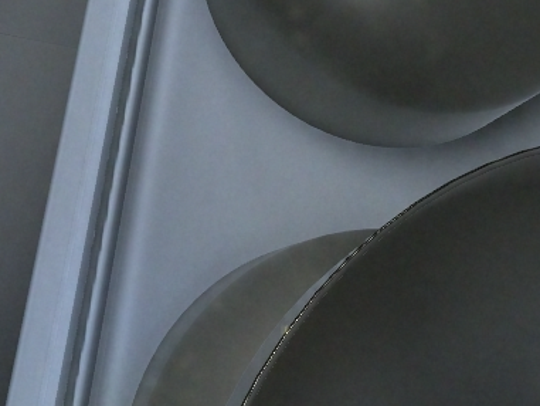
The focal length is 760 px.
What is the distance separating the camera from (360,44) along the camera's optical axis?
0.631 feet

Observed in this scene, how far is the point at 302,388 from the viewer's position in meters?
0.117

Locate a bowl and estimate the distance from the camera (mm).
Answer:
(383,4), 187 mm

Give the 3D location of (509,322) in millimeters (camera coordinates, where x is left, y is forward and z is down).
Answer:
(-42, 134, 21)

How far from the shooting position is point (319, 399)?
4.76 inches

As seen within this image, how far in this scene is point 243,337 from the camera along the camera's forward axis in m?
0.172

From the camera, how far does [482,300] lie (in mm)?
131

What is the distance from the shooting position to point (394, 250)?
0.375ft

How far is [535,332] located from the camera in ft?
0.446

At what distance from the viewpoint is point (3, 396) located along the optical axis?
102.2cm

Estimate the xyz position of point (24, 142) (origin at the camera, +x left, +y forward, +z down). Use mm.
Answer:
(348, 1075, -88)
